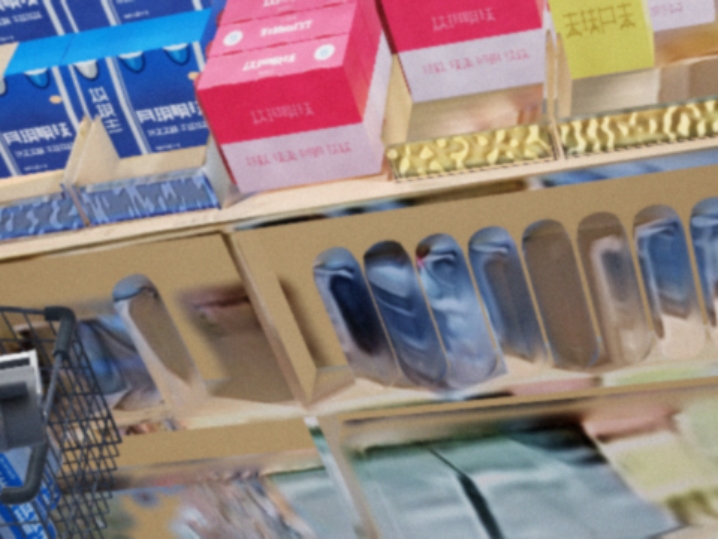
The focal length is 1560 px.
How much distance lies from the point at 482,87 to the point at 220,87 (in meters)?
0.35

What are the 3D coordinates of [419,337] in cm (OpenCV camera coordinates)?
(8.1, 9.1, 207.7)

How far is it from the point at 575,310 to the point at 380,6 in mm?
460

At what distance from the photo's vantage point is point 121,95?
6.736ft

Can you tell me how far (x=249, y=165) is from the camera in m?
1.96

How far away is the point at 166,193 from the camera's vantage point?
1.98 metres

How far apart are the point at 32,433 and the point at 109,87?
2.257 feet

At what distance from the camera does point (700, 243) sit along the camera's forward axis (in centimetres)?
190.5

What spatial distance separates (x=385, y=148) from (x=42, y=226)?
48.0cm

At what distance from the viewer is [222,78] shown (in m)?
1.89

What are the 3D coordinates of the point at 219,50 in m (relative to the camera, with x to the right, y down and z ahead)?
(-0.174, -0.273, 1.944)

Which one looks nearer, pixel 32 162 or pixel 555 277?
pixel 555 277

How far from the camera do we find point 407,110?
78.77 inches

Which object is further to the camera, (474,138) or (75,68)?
(75,68)

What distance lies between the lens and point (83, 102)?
2070mm

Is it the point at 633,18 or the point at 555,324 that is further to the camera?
the point at 555,324

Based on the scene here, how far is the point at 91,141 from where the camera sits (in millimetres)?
2052
